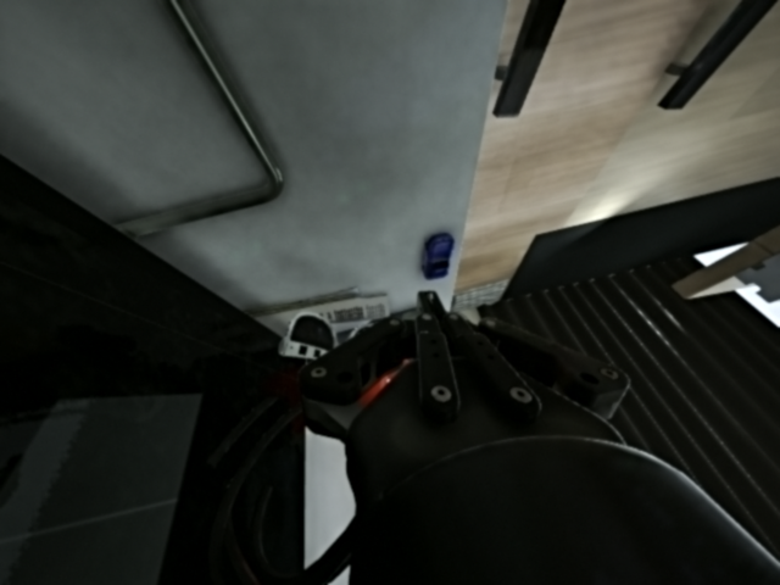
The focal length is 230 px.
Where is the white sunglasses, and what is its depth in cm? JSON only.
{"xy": [299, 336], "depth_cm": 20.0}
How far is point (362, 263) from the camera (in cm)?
27.4
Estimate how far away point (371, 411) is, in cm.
7.4
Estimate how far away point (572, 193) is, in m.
1.057
